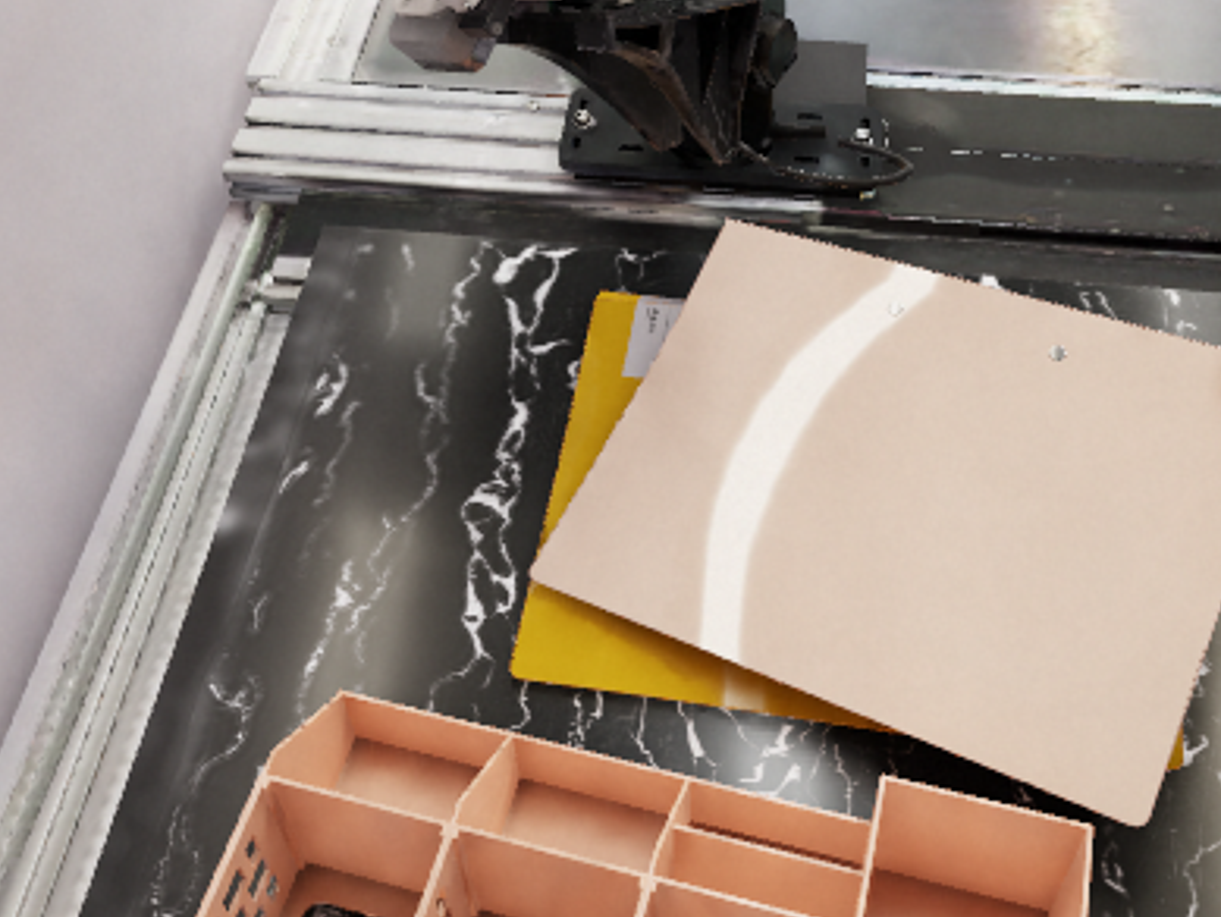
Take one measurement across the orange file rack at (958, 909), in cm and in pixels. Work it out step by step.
True span ~ 34.6 cm
Edges: (229, 844), (1092, 844)
Span in the image = 1092 - 229 = 863 px
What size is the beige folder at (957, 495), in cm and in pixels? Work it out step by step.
True span ~ 30.6 cm
Edges: (650, 369), (1220, 603)
Span in the image = sqrt((1220 - 650)**2 + (603 - 369)**2) = 616 px
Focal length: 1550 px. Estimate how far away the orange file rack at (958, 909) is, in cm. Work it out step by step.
Distance from the camera = focal length * true span / span in the image = 1550 * 34.6 / 863 = 62.1 cm
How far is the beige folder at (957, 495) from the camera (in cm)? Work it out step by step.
Distance from the camera = focal length * true span / span in the image = 1550 * 30.6 / 616 = 77.0 cm
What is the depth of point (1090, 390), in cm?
76.6
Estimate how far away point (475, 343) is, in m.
0.891
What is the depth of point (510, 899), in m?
0.651
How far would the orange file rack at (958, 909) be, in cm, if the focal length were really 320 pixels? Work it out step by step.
Distance from the camera = focal length * true span / span in the image = 320 * 34.6 / 863 = 12.8 cm
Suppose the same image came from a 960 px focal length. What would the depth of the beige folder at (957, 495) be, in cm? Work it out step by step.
Distance from the camera = focal length * true span / span in the image = 960 * 30.6 / 616 = 47.7 cm
